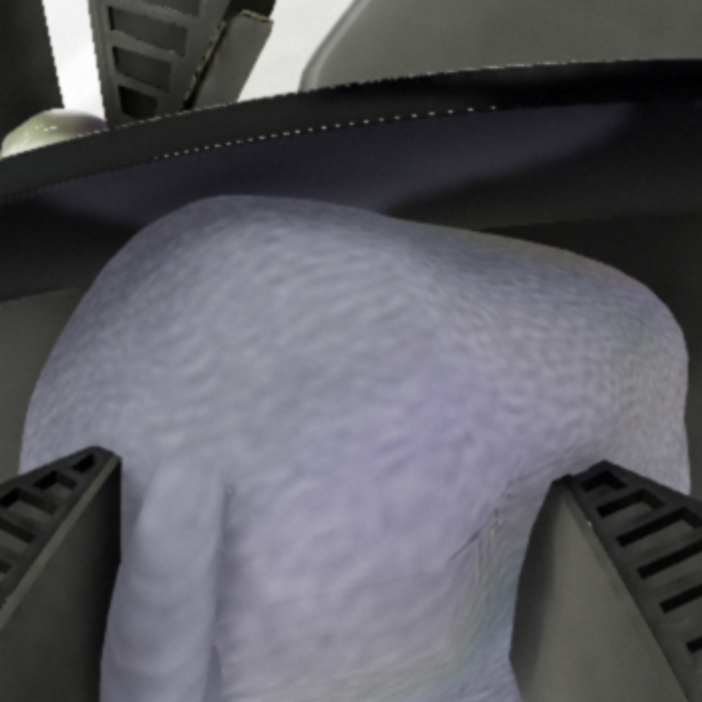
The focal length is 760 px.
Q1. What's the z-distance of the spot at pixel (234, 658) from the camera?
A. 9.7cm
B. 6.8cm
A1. B

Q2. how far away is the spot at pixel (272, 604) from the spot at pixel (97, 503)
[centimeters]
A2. 1.8cm.

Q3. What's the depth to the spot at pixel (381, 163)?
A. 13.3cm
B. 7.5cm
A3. B

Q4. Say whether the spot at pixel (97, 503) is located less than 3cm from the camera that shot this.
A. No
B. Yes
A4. A

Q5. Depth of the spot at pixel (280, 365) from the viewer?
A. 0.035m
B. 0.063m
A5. B

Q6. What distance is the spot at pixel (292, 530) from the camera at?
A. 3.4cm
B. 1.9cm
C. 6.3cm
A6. C

